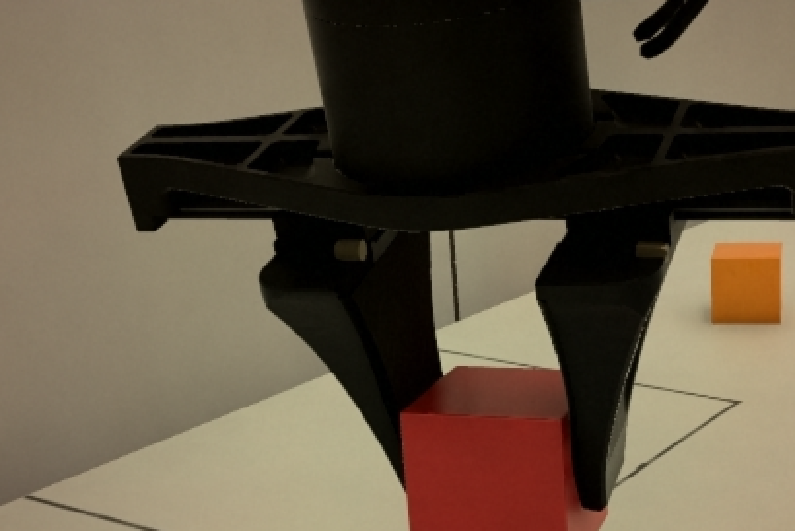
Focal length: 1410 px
The estimated width of the orange block at pixel (749, 271) is 1.6 in.
In the comparison between the orange block at pixel (749, 271) and the red block at pixel (463, 446), the closer to the camera is the red block.
